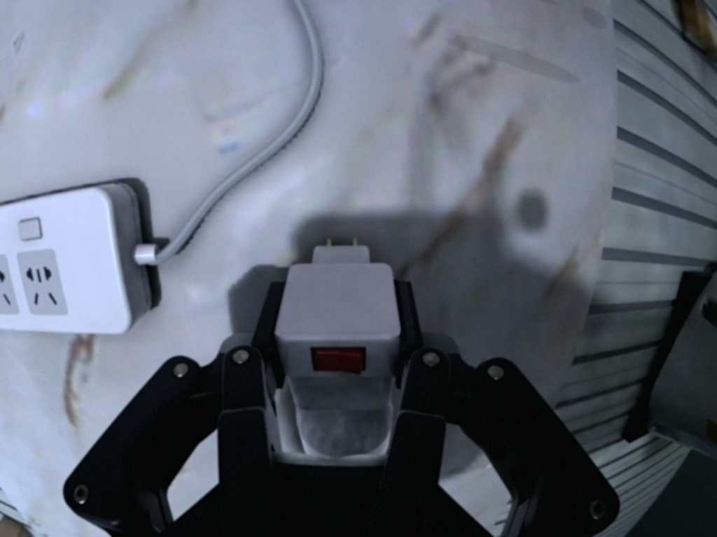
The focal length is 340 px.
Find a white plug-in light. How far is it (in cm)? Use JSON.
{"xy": [353, 315], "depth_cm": 11.1}
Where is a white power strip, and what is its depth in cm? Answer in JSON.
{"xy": [99, 283], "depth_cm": 12.8}
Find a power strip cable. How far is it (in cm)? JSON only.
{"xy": [181, 236], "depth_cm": 14.9}
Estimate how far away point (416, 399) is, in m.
0.081
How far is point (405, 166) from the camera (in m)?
0.167
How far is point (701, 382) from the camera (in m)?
0.197
